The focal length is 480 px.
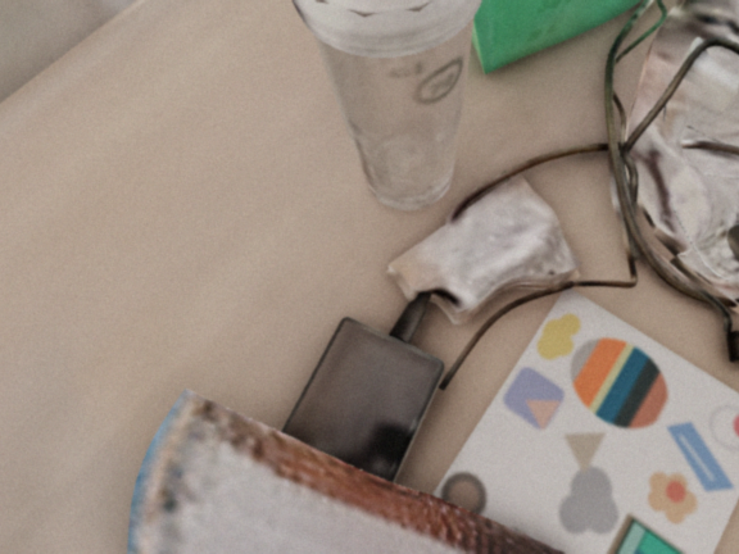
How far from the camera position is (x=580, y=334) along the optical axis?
0.32 m

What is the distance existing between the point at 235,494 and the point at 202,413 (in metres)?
0.05

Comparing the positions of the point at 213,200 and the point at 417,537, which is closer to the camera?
the point at 417,537

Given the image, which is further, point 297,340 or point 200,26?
point 200,26

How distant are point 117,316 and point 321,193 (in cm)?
17.7

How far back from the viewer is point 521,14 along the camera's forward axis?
35.2 cm

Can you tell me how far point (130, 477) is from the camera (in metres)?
0.34

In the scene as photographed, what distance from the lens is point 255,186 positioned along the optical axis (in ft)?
1.31

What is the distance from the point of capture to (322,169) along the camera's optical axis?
0.40 meters

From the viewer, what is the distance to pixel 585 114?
0.38 meters

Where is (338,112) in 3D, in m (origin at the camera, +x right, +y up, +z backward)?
(-0.026, 0.141, -0.416)

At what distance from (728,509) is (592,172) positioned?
0.809 feet

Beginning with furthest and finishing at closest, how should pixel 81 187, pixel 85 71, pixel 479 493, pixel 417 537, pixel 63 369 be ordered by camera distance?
pixel 85 71 > pixel 81 187 > pixel 63 369 > pixel 479 493 > pixel 417 537

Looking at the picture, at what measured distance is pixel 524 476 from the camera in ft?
0.97

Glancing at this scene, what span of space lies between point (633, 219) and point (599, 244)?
2.8 centimetres

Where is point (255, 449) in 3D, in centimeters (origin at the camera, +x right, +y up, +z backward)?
(-6.2, -9.6, -27.5)

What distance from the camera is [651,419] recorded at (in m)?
0.30
